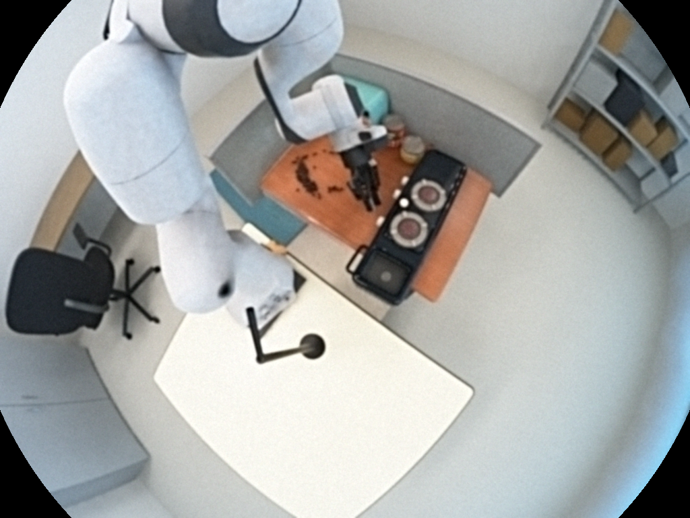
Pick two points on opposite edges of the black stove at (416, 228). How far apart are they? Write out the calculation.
Physical span ≈ 13.7 cm
Endpoints: (388, 212), (435, 239)
Span in pixels = sqrt((435 - 388)^2 + (239 - 212)^2) = 54 px
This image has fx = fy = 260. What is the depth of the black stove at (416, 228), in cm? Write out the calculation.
Depth = focal length * physical span / span in pixels = 260 * 13.7 / 54 = 66.0 cm
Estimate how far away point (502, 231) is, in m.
1.369
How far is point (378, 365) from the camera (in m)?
0.595
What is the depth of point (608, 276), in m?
1.181
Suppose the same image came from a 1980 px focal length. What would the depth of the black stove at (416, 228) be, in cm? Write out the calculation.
Depth = focal length * physical span / span in pixels = 1980 * 13.7 / 54 = 502.3 cm
